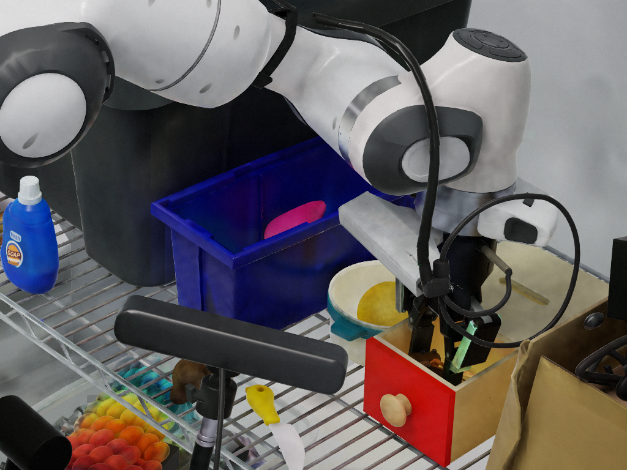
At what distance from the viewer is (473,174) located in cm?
174.8

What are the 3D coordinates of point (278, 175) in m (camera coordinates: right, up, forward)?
(-0.037, 0.063, 2.112)

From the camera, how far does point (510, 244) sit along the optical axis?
2029 millimetres

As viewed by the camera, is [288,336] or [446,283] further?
[446,283]

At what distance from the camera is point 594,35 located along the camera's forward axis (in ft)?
9.25

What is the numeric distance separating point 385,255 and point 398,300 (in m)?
0.16

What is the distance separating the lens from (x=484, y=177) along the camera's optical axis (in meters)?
1.75

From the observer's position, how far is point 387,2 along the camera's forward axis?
2.10 meters

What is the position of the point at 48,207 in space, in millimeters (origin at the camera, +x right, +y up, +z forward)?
(-279, 29, 2074)

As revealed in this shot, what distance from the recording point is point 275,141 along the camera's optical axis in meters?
2.13

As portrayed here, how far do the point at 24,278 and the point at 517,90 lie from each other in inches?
25.00

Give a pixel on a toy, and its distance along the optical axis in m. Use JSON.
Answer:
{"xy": [286, 439], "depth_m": 1.905}

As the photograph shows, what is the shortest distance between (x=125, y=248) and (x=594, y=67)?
0.99m

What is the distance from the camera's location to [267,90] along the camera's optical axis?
2081 millimetres

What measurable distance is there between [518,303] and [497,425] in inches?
4.79

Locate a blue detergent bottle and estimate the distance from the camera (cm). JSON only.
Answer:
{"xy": [30, 257], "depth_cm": 207.6}

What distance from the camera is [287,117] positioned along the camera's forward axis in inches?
83.72

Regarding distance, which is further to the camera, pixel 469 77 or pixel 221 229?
pixel 221 229
